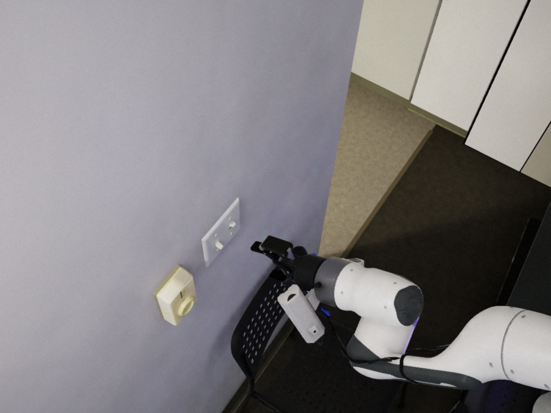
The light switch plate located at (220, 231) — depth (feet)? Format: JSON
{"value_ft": 4.0}
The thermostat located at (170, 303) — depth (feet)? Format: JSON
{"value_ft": 3.6}
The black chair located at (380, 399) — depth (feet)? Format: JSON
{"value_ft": 6.0}
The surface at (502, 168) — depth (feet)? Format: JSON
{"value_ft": 9.3}
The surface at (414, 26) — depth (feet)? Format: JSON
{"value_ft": 8.4}
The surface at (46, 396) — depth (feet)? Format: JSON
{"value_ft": 3.1}
